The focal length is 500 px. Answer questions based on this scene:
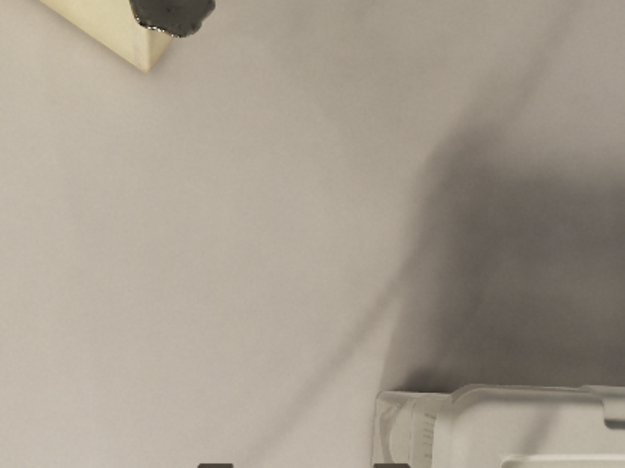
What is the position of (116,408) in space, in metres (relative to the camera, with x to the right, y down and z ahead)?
(-0.108, 0.096, 0.269)

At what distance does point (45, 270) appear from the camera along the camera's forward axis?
0.265 meters

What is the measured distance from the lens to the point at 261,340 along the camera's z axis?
11.72 inches

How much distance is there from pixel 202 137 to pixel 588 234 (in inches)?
11.19

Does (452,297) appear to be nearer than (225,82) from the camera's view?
No

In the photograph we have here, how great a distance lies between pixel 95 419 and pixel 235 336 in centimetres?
8.7

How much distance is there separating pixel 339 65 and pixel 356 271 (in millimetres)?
134

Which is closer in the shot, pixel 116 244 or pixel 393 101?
pixel 116 244

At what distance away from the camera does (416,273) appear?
0.334 meters

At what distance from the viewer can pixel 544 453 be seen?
207 mm

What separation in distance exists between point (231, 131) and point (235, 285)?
9.3cm

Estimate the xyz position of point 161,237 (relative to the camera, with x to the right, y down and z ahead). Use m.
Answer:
(-0.087, 0.002, 0.286)

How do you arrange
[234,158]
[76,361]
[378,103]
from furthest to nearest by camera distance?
[378,103] → [234,158] → [76,361]

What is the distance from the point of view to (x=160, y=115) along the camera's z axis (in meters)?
0.292

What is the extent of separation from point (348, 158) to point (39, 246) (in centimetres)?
19.0

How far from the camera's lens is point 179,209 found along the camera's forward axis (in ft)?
0.953

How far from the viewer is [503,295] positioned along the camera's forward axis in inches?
13.87

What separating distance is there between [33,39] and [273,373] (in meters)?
0.234

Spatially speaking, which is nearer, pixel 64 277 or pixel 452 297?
pixel 64 277

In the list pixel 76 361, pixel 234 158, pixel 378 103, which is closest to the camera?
pixel 76 361

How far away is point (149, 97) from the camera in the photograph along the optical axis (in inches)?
11.47

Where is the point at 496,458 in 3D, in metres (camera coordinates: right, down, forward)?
(0.071, 0.087, 0.199)

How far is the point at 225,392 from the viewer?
0.946ft
